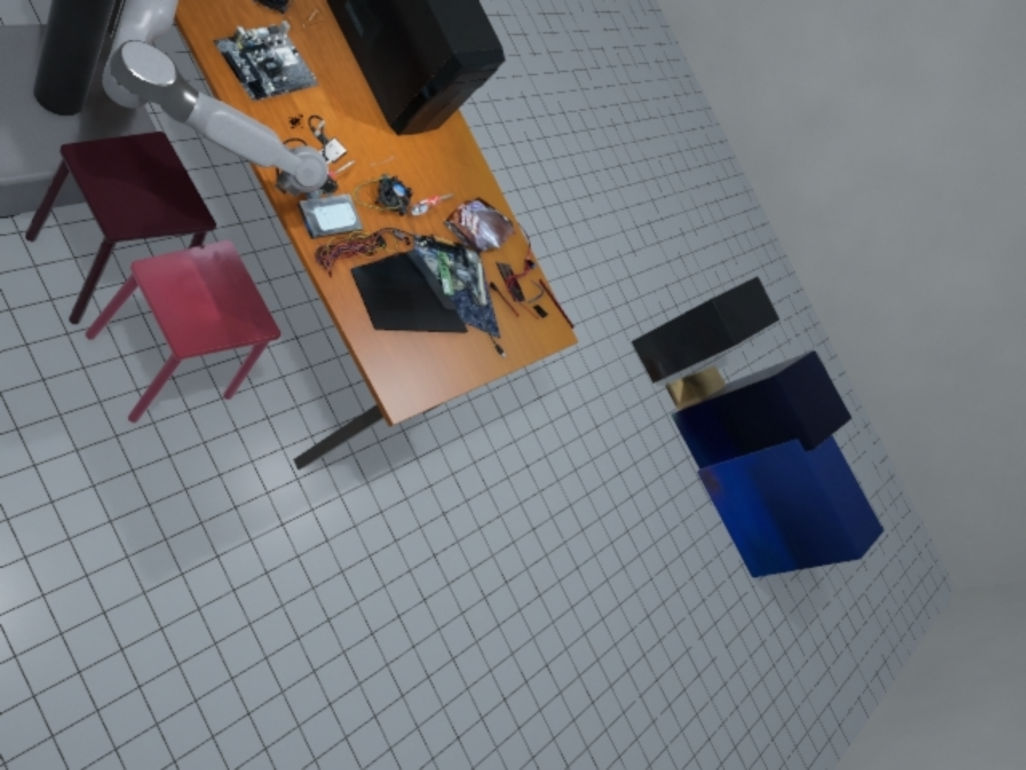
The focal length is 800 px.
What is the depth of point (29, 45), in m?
2.294
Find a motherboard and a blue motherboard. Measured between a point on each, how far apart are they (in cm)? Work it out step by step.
Motherboard: pixel (260, 53), depth ≈ 209.5 cm
Blue motherboard: pixel (467, 263), depth ≈ 226.9 cm
Gap across the image ≈ 74.2 cm
Depth gap = 226.9 − 209.5 = 17.4 cm
Total distance = √(gap across the image² + depth gap²) = √(74.2² + 17.4²) = 76.2 cm
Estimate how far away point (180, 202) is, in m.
2.119
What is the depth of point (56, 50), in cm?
206.6
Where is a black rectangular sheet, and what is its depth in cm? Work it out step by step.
Position in the image: (412, 287)
Edges: (391, 255), (421, 331)
Size in pixels = √((421 − 391)² + (331 − 255)²) = 82 px
Real size ≈ 22.1 cm
Depth = focal length × real size ÷ size in pixels = 800 × 22.1 ÷ 82 = 215.6 cm
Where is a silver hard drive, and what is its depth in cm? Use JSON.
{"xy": [335, 210], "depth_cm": 205.9}
